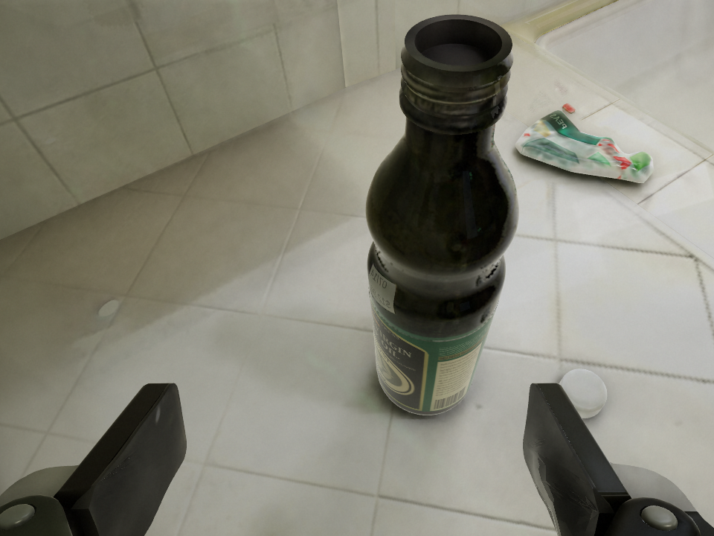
Question: Which is closer to where the photo was taken from, the dark glass bottle at (451, 162) or the crumpled wrapper at (550, 135)? Format: JSON
Answer: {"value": "dark glass bottle"}

Question: Quick one: the spot at (675, 475) or the spot at (455, 247), which is farther out from the camera? Format: JSON
Answer: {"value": "spot at (675, 475)"}

Question: Which is more close to camera, the spot at (642, 61) or the spot at (330, 509)? Format: JSON
Answer: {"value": "spot at (330, 509)"}

Question: How much is the distance from the dark glass bottle at (451, 162) to the crumpled wrapper at (550, 135)? I need it in centimeters. A rough figure will do. Format: JSON
Answer: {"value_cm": 33}

